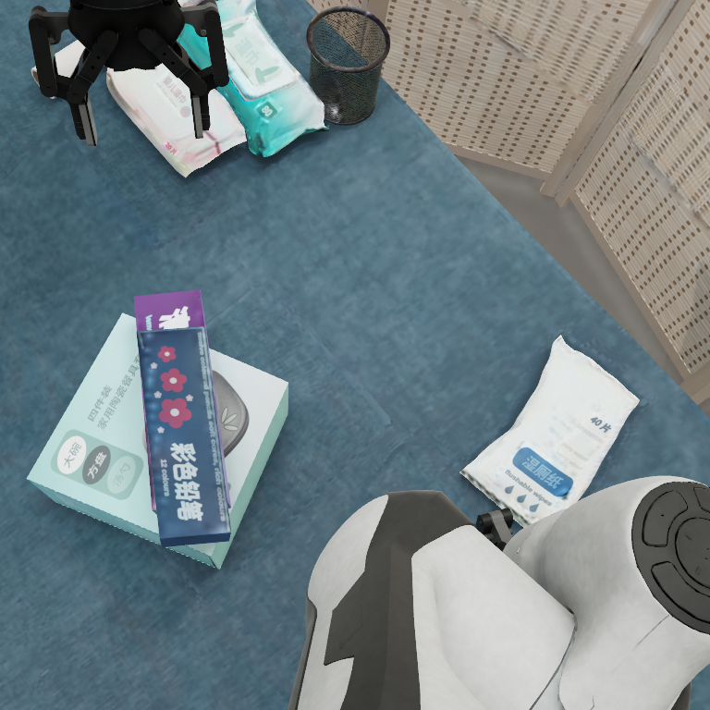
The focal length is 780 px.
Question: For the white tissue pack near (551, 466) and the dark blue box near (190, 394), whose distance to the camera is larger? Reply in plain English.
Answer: Probably the white tissue pack.

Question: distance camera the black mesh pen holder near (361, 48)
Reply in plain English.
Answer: I'd estimate 90.4 cm.

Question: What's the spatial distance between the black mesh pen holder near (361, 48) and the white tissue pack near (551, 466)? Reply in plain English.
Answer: That's roughly 51.9 cm.

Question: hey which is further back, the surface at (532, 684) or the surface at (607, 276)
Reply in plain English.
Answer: It's the surface at (607, 276).

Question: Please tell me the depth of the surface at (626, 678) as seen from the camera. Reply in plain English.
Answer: The surface at (626, 678) sits about 33.5 cm away.

